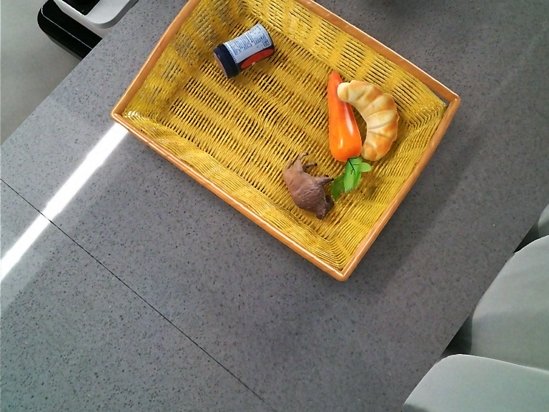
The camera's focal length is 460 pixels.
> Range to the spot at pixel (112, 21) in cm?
81.0 centimeters.
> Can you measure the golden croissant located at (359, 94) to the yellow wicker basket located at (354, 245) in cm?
20.0 centimeters.
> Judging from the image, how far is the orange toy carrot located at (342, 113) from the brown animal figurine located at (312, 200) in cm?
12.6 centimeters.
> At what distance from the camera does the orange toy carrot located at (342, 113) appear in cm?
61.5 centimeters.
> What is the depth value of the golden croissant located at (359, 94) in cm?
60.4 centimeters.
